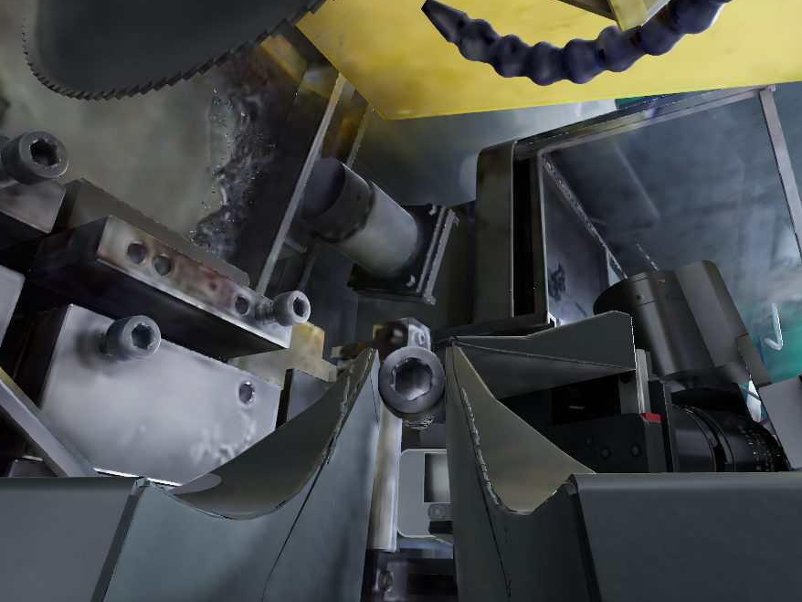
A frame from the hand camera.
I need to know whether the blue coolant hose @ (517, 59) is less than 8 centimetres from the hand's fingertips. Yes or no? No.
